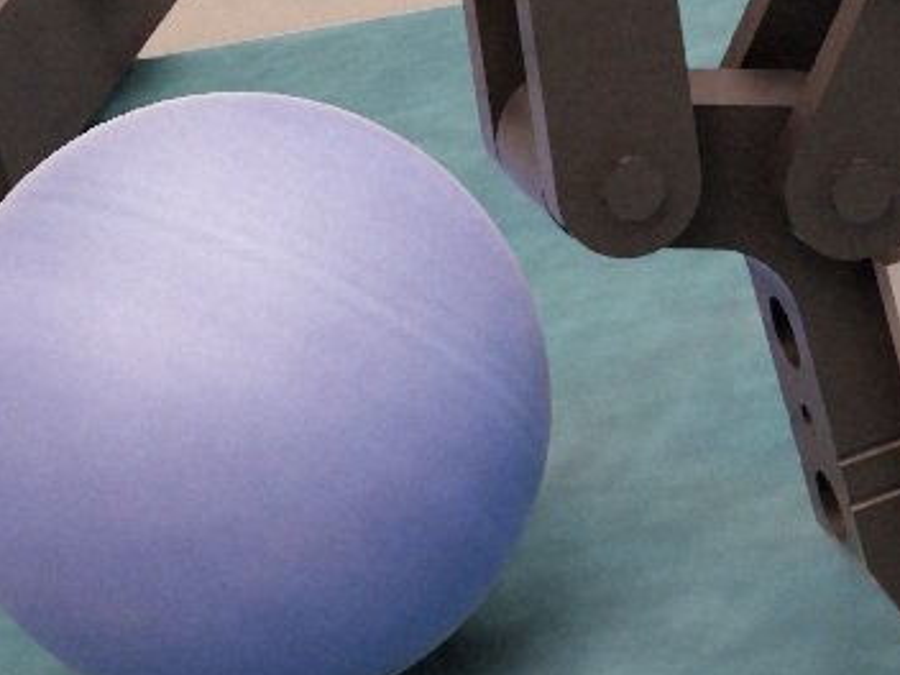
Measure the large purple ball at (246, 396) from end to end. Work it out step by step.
Actual size: about 6.2 cm
Edges: (17, 626), (459, 184)
Apparent size = sqrt((459 - 17)^2 + (626 - 184)^2) = 625 px
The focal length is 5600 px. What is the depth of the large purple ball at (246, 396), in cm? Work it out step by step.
Depth = focal length * actual size / apparent size = 5600 * 6.2 / 625 = 55.6 cm
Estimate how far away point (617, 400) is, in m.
0.640
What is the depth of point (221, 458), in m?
0.540
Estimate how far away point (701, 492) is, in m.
0.605
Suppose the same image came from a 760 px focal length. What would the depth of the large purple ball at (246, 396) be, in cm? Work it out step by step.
Depth = focal length * actual size / apparent size = 760 * 6.2 / 625 = 7.5 cm
